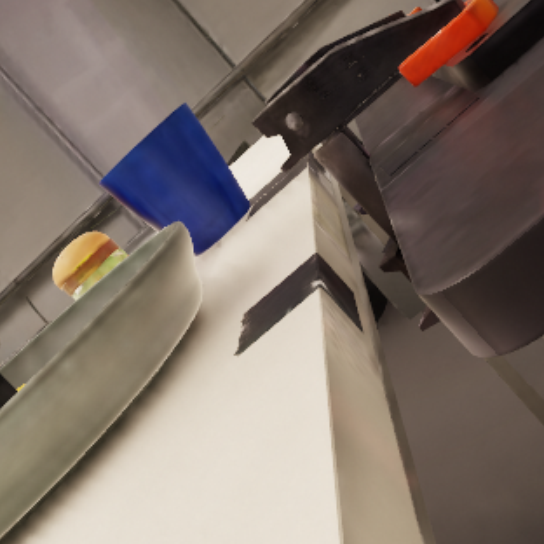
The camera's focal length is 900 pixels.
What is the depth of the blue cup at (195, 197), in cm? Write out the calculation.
True size ≈ 8.1 cm
Edges: (139, 141), (230, 231)
Size in pixels = √((230 - 139)² + (231 - 141)²) = 128 px
Distance = focal length · true size / size in pixels = 900 · 8.1 / 128 = 57.0 cm
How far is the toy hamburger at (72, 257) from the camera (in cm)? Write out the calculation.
True size ≈ 6.0 cm
Edges: (54, 278), (98, 231)
Size in pixels = √((98 - 54)² + (278 - 231)²) = 64 px
Distance = focal length · true size / size in pixels = 900 · 6.0 / 64 = 84.4 cm
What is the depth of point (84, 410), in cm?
30.7
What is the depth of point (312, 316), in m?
0.253
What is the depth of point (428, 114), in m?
0.365
